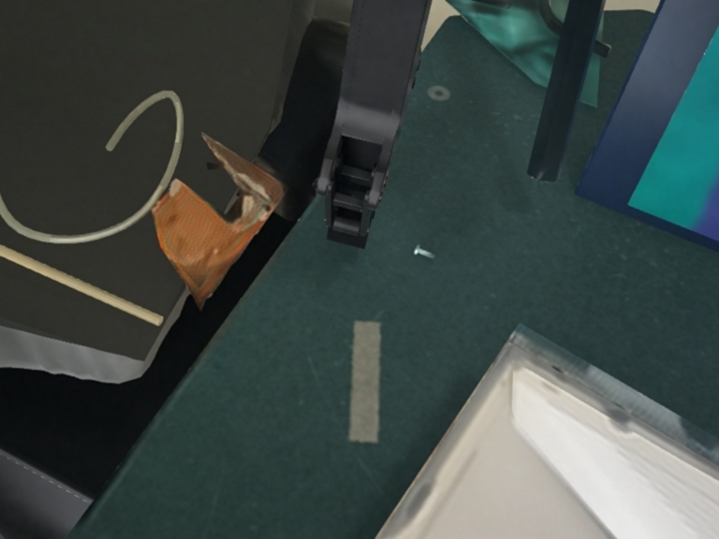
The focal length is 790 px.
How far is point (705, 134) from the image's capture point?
1.224ft

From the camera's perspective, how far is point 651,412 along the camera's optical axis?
27.8cm

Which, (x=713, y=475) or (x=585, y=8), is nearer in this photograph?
(x=713, y=475)

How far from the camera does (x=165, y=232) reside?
0.462 metres

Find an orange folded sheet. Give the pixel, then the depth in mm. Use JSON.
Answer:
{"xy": [207, 247], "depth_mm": 456}

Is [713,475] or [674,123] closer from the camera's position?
[713,475]

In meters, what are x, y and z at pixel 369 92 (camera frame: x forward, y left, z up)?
(0.280, -0.003, 0.063)

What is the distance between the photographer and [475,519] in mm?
247

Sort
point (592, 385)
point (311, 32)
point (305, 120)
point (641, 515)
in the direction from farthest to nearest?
point (311, 32), point (305, 120), point (592, 385), point (641, 515)

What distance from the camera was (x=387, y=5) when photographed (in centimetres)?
25.1

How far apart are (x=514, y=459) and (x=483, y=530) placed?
0.087ft

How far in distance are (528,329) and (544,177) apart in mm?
107

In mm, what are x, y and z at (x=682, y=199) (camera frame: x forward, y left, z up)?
(395, -161, 35)

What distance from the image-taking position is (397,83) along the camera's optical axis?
0.899ft

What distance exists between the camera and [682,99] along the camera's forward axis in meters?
0.369

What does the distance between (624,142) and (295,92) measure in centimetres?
25.8

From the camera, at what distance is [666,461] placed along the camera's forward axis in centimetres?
25.7

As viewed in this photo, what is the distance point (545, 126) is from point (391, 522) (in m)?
0.205

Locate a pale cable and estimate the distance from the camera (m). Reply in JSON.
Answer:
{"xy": [116, 136], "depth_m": 0.497}
